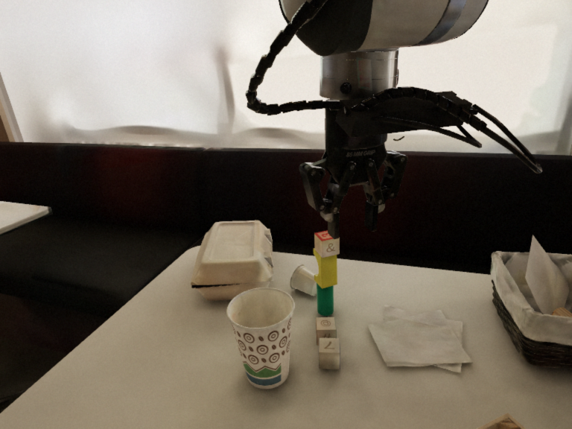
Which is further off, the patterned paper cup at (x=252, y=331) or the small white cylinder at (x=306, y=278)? the small white cylinder
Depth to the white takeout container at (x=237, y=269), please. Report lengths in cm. 68.0 centimetres
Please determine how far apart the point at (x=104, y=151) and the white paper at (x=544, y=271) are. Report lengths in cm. 166.3 centimetres
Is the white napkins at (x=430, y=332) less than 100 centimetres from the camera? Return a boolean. true
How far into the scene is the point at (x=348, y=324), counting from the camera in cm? 62.7 centimetres
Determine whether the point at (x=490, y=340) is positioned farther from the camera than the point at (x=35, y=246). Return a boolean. false
